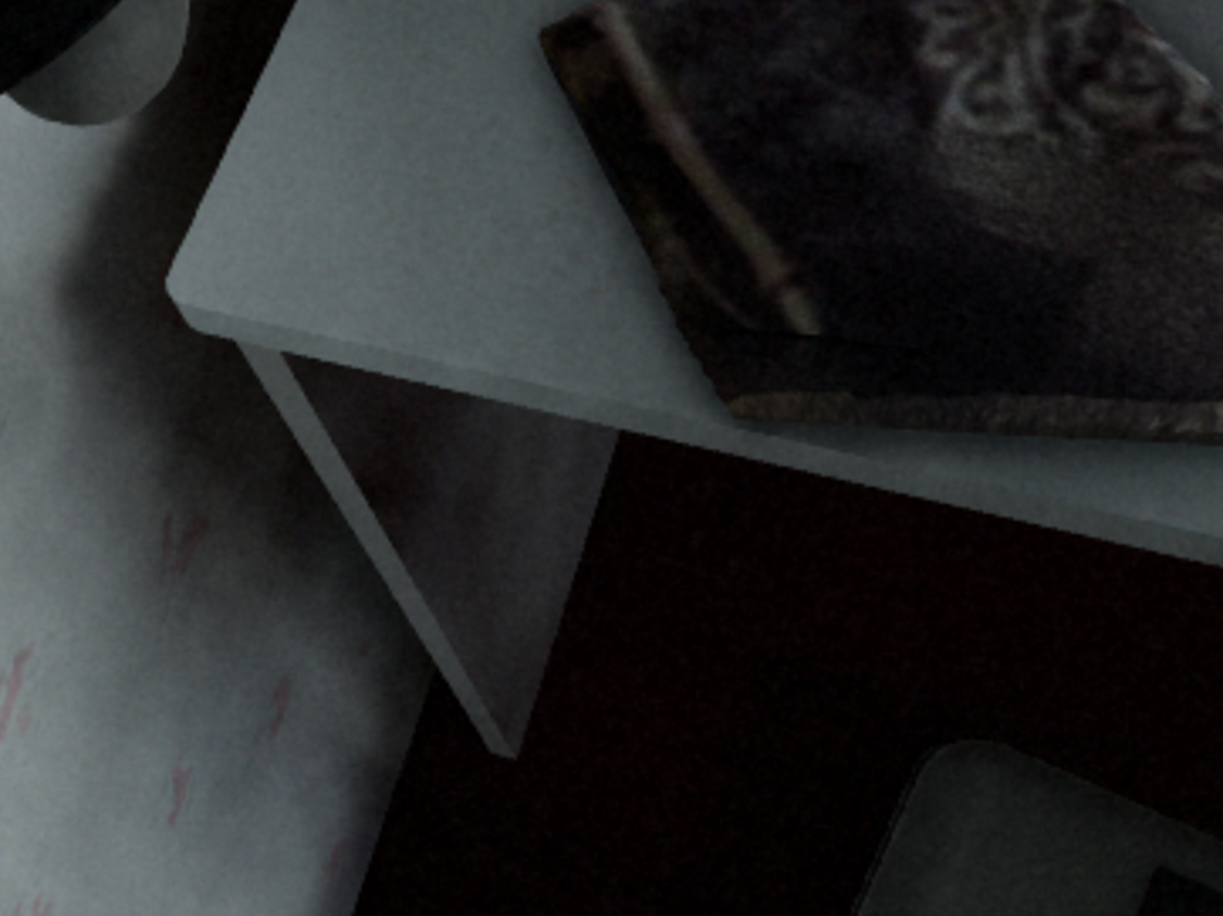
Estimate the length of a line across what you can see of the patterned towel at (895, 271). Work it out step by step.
Actual size ~ 19.4 cm
Endpoints: (707, 378), (1214, 91)
Size in pixels = sqrt((1214 - 707)**2 + (378 - 91)**2) = 583 px
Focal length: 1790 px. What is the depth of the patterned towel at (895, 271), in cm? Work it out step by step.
Depth = focal length * actual size / size in pixels = 1790 * 19.4 / 583 = 59.6 cm
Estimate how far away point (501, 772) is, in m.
1.337
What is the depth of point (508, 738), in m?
1.297
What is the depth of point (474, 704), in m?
1.214
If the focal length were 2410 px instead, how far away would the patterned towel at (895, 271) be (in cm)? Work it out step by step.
Depth = focal length * actual size / size in pixels = 2410 * 19.4 / 583 = 80.2 cm
